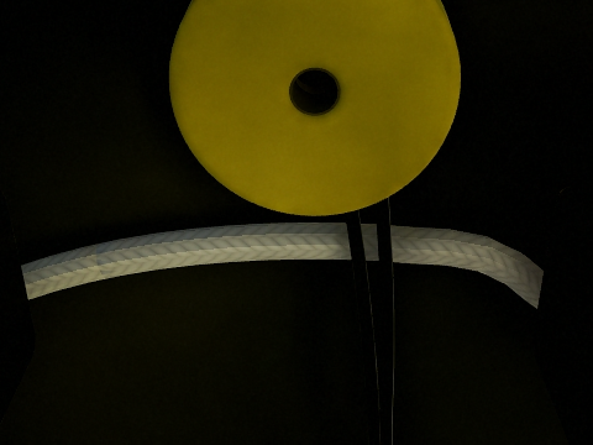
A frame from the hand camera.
Give me the depth of the spot at x=376, y=425. Tell me briefly.
Answer: Roughly 0.120 m from the viewpoint.
Checking: how far is the spot at x=48, y=307 from my camera right now? Answer in a sentence.
Answer: It's roughly 0.126 m from the lens.
Say the depth of the spot at x=290, y=343. Answer in a sentence.
Answer: I'd say 0.130 m.
In three-dimensional space, how far apart are the white cord near x=287, y=234 and the spot at x=283, y=284? Answer in a sentence.
Answer: I'd say 0.013 m.
Can you tell how far the spot at x=101, y=268 is from the camera? Answer in a sentence.
Answer: The depth is 0.115 m.
Along the viewing direction, how far away is the white cord near x=287, y=234? Tell me briefly.
Answer: Somewhere near 0.113 m.
Give me the depth of the spot at x=283, y=284. Tell me briefly.
Answer: Looks like 0.123 m.
Say which is more distant from the camera: the spot at x=150, y=381 or the spot at x=386, y=9. Tell me briefly.
Answer: The spot at x=150, y=381.
